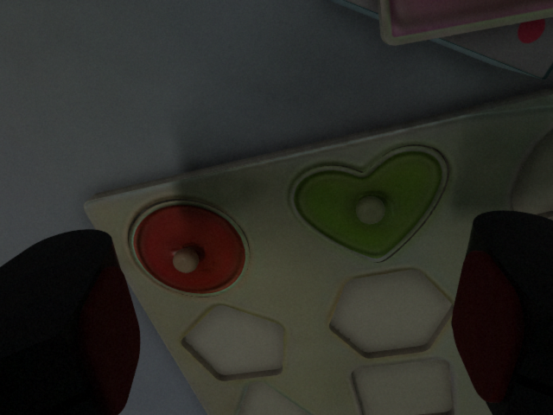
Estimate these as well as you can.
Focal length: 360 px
Prompt: Depth to the spot at (549,43), please. Answer in cm.
Response: 11.2

Prompt: distance camera the spot at (364,324)
Answer in cm.
Response: 21.8

Prompt: camera to the spot at (329,349) distance pls
Answer in cm.
Response: 22.3

Prompt: How far is the spot at (511,147) from where the picture was taken? Answer in cm.
Response: 15.6

Prompt: the depth at the spot at (214,365)? Answer in cm.
Response: 24.3

Prompt: Am I right that the spot at (276,118) is closer to the camera than the spot at (214,386), or not?
Response: yes

Prompt: Straight-line distance, the spot at (329,349) to the spot at (276,118)? Answer in cm.
Response: 14.4

